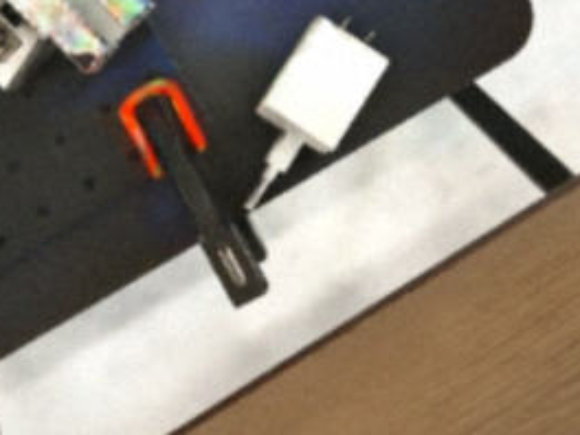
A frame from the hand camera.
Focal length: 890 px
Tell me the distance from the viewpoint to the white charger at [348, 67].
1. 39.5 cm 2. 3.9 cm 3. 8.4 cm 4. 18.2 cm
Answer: 1.
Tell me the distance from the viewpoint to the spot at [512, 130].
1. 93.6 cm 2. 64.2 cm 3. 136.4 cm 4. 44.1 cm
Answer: 1.
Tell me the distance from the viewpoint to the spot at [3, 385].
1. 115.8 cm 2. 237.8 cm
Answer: 1.
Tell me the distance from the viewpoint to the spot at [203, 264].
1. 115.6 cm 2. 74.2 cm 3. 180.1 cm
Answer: 1.
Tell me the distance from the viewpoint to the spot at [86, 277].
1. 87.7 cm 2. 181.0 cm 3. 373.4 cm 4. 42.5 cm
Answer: 4.
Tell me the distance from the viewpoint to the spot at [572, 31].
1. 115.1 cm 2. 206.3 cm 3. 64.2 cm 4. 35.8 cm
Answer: 1.
